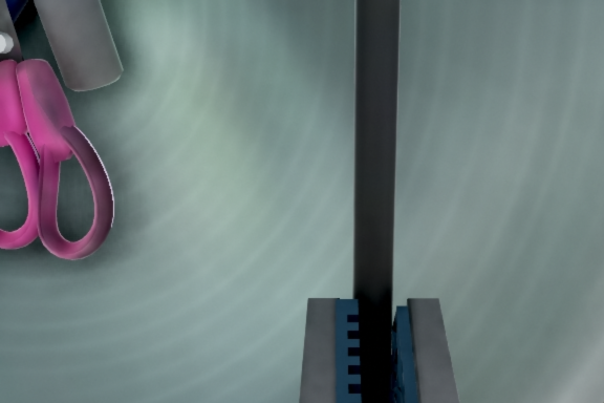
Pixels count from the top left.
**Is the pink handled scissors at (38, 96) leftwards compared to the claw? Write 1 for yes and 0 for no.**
1

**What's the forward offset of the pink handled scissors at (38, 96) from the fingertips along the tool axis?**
~110 mm

